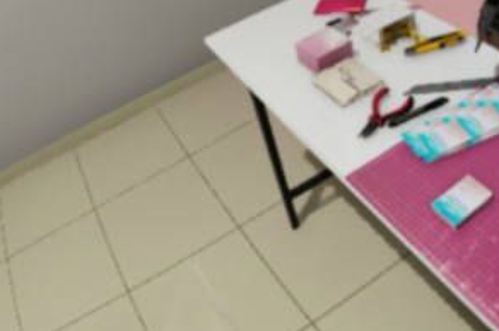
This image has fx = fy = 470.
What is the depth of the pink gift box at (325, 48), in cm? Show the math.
Physical size: about 11.8 cm
Opposite edges: (299, 62), (349, 37)
Apparent size = sqrt((349 - 299)^2 + (62 - 37)^2) = 56 px
Distance = focal length * physical size / apparent size = 470 * 11.8 / 56 = 99.0 cm
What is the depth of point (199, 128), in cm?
208.8
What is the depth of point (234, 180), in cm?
181.9
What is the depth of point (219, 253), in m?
1.568
